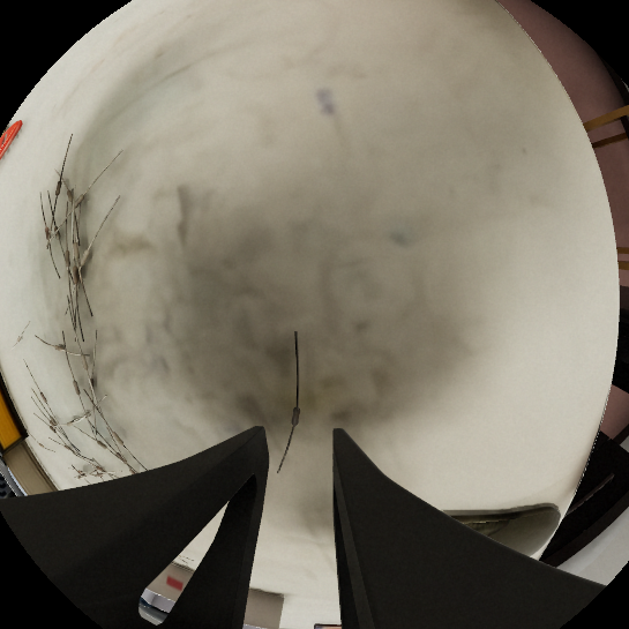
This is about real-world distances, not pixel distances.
Input: I'm wondering how far the spot at <324, 517> is from the spot at <91, 394>.
Output: 4.7 inches
Input: At what distance from the camera does the spot at <452, 429> appear?
Output: 3.2 inches
Input: Give me the depth of the spot at <324, 517>.
Output: 3.6 inches
Input: What's the z-distance of the spot at <95, 225> from the camera?
Output: 2.9 inches
Input: The spot at <449, 361> is how far from the camera?
Output: 3.0 inches
Input: Depth-wise, the spot at <506, 485> or the spot at <564, 214>: which comes first?
Output: the spot at <564, 214>
Input: What's the distance from my viewpoint to the spot at <91, 394>?
Output: 3.3 inches
